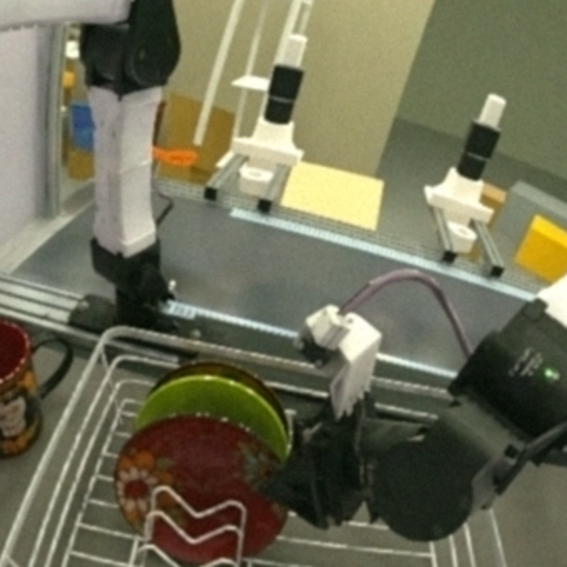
Going straight from the surface at x=142, y=130 to the surface at x=279, y=95 covers 820 millimeters.
From where the picture was taken, the surface at x=296, y=366 is about 512 millimeters away.
The camera is separated from the surface at x=279, y=95 by 1231 millimeters.
The front-to-back separation from the surface at x=142, y=130 back to the surface at x=284, y=249 is 485 millimeters.
distance from the surface at x=19, y=84 to the surface at x=296, y=366 is roughly 665 millimeters
